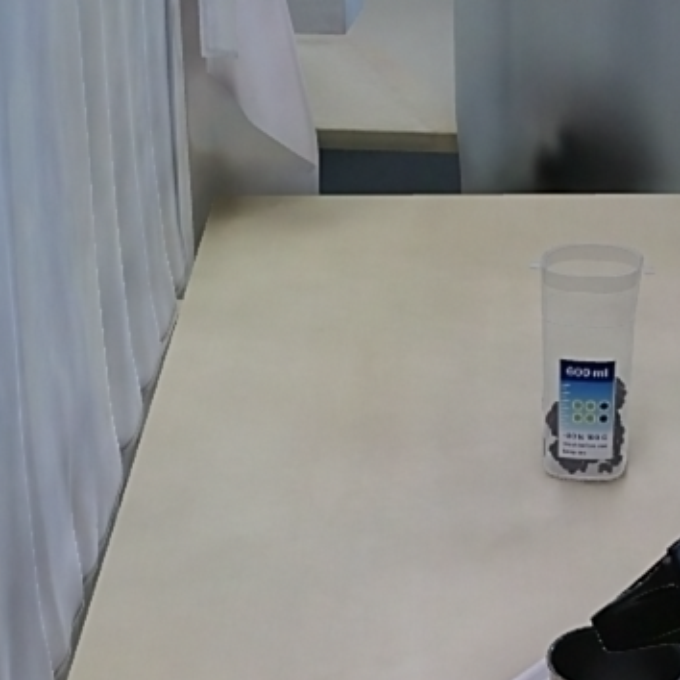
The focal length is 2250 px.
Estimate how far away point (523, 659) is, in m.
1.461
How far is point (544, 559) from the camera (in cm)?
158.8
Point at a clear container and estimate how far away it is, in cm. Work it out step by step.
Pixel: (602, 381)
Edges: (592, 243), (592, 480)
Apparent size = 480 − 243 = 237 px
True size ≈ 17.8 cm
Distance from the camera = focal length × true size / apparent size = 2250 × 17.8 / 237 = 169.0 cm
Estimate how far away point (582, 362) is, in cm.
165.9
